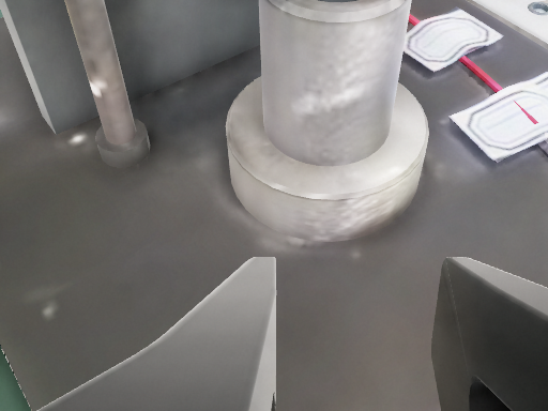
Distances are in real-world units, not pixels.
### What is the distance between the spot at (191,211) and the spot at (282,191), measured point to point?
about 3.4 centimeters

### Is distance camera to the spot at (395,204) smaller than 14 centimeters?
no

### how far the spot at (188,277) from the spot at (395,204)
about 6.1 centimeters

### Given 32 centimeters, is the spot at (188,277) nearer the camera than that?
yes

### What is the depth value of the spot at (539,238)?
about 18.0 centimeters

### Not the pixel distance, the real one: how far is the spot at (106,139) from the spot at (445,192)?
about 10.5 centimeters

